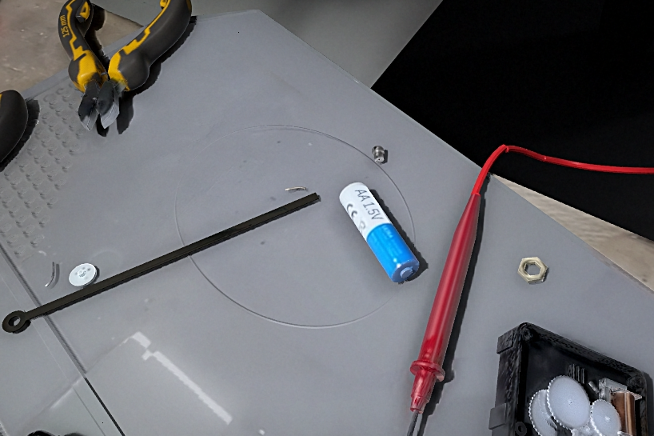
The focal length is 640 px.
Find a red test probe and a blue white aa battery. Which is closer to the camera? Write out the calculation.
Red test probe: at (431, 343), depth ≈ 24.2 cm
Blue white aa battery: at (382, 245), depth ≈ 26.9 cm
Depths: 24.2 < 26.9
Closer to the camera: red test probe
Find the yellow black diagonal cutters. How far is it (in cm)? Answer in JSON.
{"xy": [177, 18], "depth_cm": 37.4}
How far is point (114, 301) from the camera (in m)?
0.28
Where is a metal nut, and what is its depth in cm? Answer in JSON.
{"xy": [533, 260], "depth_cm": 27.3}
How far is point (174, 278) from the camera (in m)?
0.28
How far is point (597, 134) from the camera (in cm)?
73.6
